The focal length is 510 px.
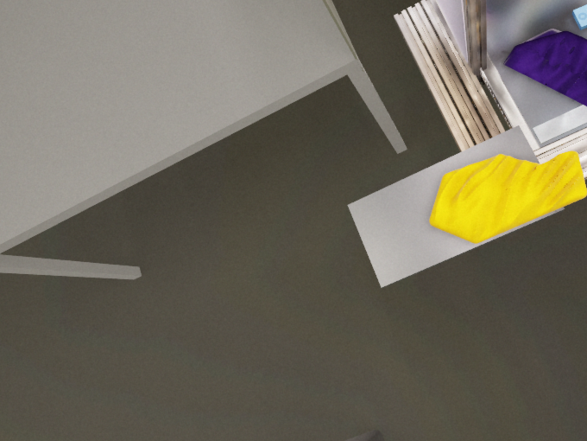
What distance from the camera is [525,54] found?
3.257 ft

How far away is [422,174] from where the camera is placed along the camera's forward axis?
104.0 cm

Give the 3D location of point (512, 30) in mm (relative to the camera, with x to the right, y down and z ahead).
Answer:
(469, -402, 1017)

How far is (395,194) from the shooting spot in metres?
1.055

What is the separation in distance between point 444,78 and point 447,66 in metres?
0.028

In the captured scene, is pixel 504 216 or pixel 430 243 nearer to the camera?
pixel 504 216

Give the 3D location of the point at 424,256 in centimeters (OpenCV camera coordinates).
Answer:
(27.2, 7.2, 101.6)

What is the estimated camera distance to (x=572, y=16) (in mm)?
975

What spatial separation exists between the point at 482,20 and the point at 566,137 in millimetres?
303

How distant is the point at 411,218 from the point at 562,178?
0.300 m

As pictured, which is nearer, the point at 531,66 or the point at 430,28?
the point at 531,66

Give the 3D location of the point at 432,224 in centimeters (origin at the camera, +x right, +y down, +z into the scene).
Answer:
(28.7, 0.7, 100.2)

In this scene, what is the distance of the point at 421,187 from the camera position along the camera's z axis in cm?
103.7

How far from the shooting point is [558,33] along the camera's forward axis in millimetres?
972

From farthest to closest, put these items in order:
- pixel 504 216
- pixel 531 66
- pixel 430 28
pixel 430 28
pixel 531 66
pixel 504 216

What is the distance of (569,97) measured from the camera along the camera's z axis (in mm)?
952

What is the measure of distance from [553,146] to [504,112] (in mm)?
119

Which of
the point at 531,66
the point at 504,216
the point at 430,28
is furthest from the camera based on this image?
the point at 430,28

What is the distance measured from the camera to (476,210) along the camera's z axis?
3.075 feet

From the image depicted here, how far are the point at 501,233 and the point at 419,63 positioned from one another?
1.353 ft

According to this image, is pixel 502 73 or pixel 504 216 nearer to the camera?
pixel 504 216

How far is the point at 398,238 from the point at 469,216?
158 millimetres

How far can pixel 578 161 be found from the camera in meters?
0.923
